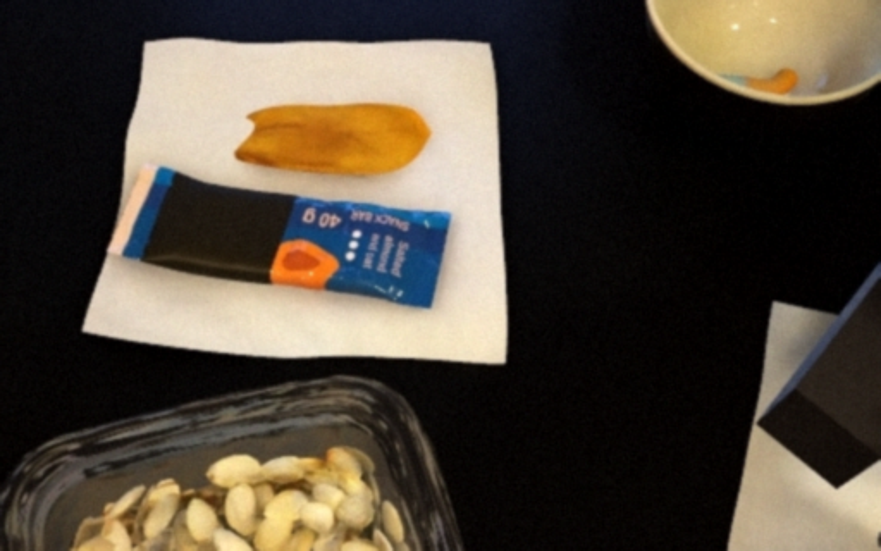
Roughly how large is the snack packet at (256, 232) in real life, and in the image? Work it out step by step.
Actual size ≈ 13.4 cm
Endpoints: (124, 211), (440, 262)
Size in pixels = √((440 - 124)² + (262 - 211)²) = 320 px
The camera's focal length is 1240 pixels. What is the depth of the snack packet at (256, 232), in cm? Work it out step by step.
Distance = focal length · actual size / size in pixels = 1240 · 13.4 / 320 = 51.9 cm
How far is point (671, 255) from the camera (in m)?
0.536
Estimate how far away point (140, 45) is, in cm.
58.7
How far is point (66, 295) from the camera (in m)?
0.515
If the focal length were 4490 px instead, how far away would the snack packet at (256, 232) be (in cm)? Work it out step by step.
Distance = focal length · actual size / size in pixels = 4490 · 13.4 / 320 = 188.0 cm
